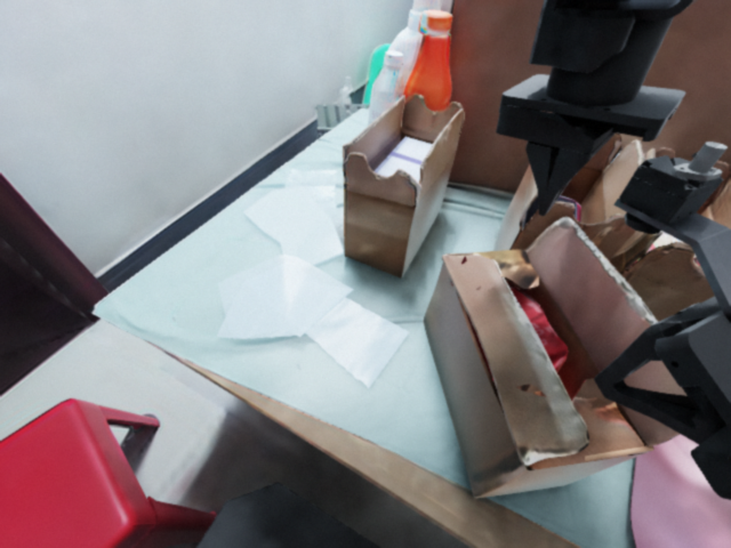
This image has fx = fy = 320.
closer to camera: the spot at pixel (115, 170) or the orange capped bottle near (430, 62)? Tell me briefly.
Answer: The orange capped bottle near (430, 62) is the nearer one.
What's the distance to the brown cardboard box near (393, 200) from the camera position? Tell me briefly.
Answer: About 41.9 centimeters.
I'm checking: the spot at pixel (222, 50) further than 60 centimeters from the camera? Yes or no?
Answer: yes
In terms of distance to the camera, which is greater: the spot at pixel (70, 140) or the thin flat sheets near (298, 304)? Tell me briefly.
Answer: The spot at pixel (70, 140) is more distant.
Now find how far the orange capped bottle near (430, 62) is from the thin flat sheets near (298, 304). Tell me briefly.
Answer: About 42.9 centimeters.
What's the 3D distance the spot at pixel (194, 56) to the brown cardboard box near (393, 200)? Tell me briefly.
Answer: The distance is about 100.6 centimeters.
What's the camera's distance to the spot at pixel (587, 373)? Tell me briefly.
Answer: Looks like 29.3 centimeters.
